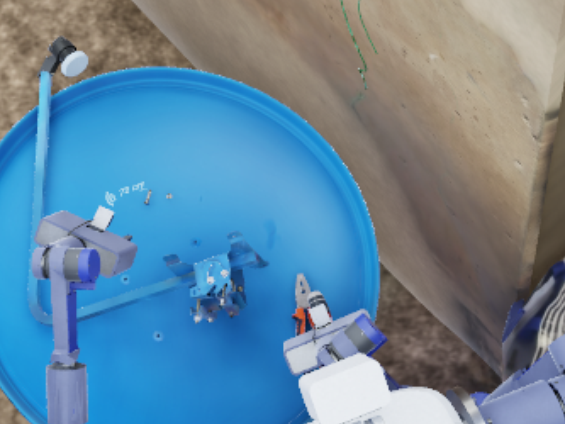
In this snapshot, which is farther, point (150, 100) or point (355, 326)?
point (150, 100)

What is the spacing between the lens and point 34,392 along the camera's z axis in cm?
424.4

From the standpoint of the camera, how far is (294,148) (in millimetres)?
4383

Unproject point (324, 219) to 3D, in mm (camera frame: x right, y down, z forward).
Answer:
(74, 13, 4320)

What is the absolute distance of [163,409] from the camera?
4.20m

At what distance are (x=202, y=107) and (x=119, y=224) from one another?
0.27 metres

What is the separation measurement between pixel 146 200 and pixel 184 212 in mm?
69

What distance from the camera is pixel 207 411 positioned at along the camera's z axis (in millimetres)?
4196

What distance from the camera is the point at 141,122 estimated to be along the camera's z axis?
173.56 inches

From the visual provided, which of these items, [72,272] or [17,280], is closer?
[72,272]

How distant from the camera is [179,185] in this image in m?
4.35

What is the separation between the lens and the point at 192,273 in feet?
13.71

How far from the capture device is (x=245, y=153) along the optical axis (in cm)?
437.1

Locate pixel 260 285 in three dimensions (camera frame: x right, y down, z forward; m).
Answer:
(-0.038, 0.127, 4.266)

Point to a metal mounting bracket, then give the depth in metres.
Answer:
[229, 282], 4.116 metres

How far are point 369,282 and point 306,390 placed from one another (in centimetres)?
81.0

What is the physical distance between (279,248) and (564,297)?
2.397 feet

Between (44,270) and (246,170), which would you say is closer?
(44,270)
